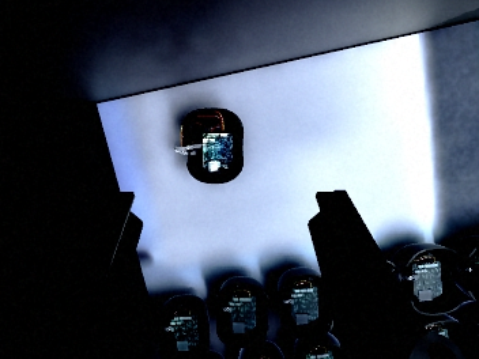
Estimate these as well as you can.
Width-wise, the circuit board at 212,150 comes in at 3.6 cm.
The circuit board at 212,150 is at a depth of 34.7 cm.
